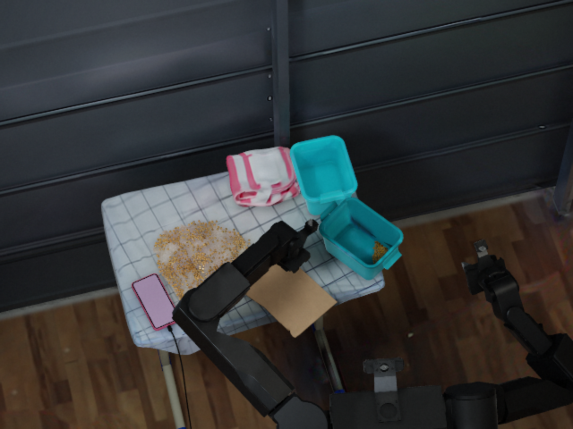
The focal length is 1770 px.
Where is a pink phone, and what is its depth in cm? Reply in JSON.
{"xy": [155, 290], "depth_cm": 457.3}
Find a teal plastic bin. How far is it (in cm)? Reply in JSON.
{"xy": [342, 231], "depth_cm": 467.1}
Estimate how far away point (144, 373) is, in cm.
530.8
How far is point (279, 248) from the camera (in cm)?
427.9
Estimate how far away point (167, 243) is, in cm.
465.2
